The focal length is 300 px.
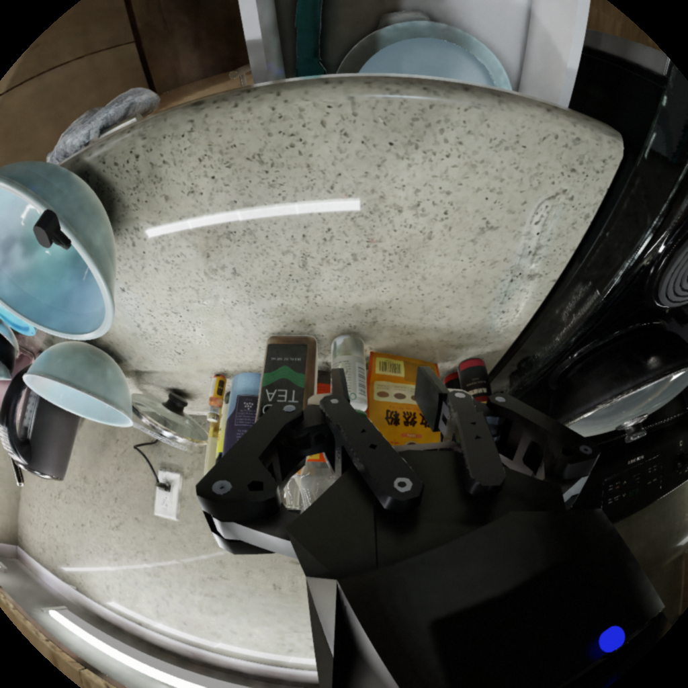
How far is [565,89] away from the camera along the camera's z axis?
0.132 m

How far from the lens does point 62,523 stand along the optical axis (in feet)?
1.564

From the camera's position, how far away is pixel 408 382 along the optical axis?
0.378m

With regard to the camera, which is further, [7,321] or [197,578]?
[197,578]

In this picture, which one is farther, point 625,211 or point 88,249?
point 625,211

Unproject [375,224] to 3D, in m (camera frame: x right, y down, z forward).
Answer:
(0.025, -0.093, 0.219)

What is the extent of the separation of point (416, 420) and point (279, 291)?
0.220 metres

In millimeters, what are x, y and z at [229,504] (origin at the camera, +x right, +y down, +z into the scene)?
(-30, 42, 67)

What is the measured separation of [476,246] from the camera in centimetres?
23.3

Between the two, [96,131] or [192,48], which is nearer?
[96,131]

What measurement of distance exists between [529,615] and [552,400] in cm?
43.4

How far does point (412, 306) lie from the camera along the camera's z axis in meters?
0.308

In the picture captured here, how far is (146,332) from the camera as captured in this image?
0.344m

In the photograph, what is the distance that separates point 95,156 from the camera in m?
0.138

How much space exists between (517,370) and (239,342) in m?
0.378

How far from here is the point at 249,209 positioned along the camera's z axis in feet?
0.665

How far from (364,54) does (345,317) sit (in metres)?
0.271
